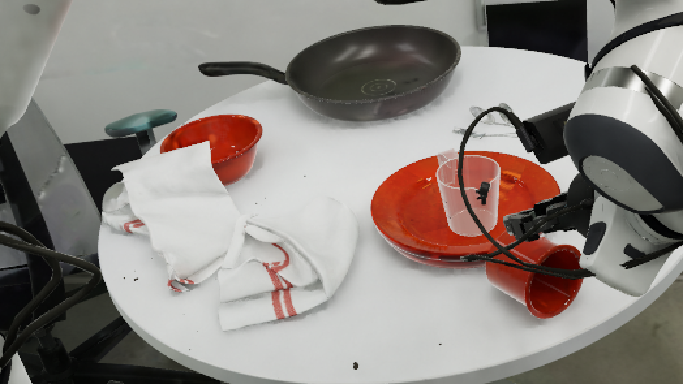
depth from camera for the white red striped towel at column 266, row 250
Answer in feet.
Estimated at 4.0 ft.

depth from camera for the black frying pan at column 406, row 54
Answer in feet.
Estimated at 5.6 ft.

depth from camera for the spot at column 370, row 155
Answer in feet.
Estimated at 4.7 ft.

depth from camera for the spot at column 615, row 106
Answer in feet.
Estimated at 2.1 ft.

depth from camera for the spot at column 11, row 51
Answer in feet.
Estimated at 1.5 ft.

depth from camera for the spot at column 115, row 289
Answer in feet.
Estimated at 4.0 ft.

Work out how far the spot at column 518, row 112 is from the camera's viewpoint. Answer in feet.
About 4.8 ft from the camera.

